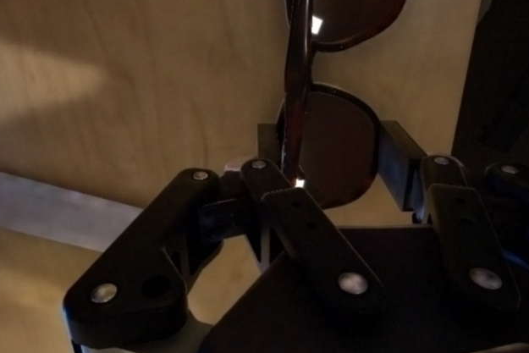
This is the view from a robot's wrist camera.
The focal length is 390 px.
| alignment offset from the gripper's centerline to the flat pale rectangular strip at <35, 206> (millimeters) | 148 left / 47 down |
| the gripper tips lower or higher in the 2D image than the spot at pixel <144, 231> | higher |
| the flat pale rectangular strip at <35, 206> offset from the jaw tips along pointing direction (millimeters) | 19 |
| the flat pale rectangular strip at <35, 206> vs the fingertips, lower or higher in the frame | lower |
